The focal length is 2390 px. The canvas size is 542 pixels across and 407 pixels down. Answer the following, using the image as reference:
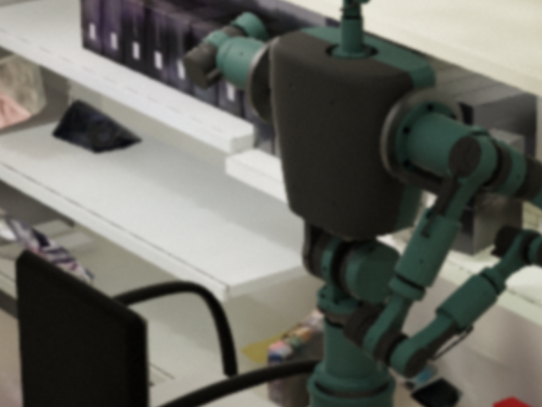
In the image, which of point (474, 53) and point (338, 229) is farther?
point (474, 53)

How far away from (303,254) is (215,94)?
120.5 cm

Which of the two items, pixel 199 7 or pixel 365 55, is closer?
pixel 365 55

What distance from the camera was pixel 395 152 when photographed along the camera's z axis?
154.73 inches

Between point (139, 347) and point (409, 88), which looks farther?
point (139, 347)

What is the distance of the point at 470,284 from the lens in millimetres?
3839

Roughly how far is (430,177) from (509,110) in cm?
102.3

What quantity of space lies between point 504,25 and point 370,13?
10.52 inches

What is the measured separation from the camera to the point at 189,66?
4380 mm

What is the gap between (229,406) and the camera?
4753 mm

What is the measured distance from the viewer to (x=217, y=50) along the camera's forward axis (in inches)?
171.92

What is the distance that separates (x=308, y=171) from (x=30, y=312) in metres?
0.706

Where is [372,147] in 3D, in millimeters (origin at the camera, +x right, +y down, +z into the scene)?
(168, -94, 3974)

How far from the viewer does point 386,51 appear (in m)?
4.068

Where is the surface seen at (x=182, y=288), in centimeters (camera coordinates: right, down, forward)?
(-17.9, 17.0, 481.8)

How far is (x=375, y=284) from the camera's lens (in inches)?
163.51

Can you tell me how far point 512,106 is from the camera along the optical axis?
4913mm
